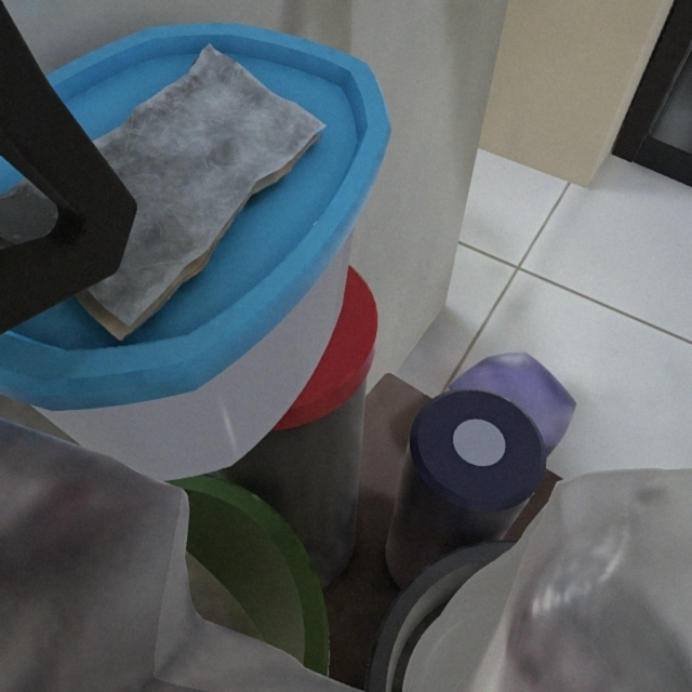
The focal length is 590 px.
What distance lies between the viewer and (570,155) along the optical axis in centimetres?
102.8

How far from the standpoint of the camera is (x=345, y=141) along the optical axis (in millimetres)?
188

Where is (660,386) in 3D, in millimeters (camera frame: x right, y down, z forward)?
(432, 56, 805)

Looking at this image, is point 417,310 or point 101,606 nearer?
point 101,606

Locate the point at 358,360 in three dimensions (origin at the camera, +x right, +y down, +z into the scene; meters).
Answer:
(0.005, 0.006, 0.236)

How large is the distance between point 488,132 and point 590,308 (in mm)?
409

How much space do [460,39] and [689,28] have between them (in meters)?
0.655

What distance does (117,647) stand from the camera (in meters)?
0.105

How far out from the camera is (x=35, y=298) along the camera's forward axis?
0.088m

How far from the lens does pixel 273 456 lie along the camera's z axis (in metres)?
0.261

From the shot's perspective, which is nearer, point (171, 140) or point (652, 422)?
point (171, 140)

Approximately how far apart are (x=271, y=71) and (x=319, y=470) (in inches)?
6.98

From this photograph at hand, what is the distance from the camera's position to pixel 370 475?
0.517 meters

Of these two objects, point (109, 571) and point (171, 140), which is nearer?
point (109, 571)

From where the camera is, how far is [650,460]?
739 mm

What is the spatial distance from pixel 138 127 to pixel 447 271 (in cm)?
66.8

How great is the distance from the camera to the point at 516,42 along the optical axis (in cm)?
94.6
